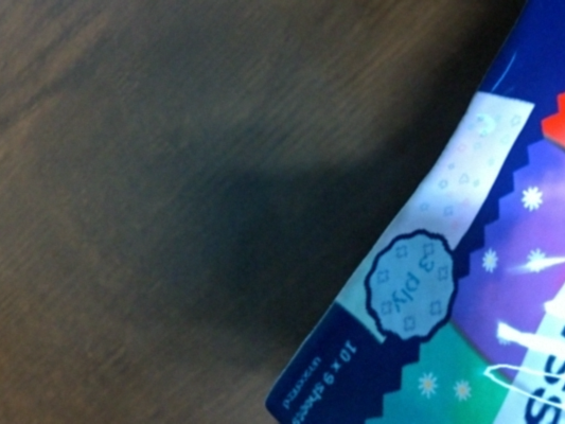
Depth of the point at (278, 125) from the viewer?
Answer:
27 cm.
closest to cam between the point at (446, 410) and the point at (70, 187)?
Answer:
The point at (446, 410).
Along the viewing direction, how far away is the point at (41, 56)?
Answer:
32 cm.
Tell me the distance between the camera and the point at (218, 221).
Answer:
27 cm.
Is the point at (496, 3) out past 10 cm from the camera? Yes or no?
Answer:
Yes.
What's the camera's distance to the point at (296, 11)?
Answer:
27 cm.
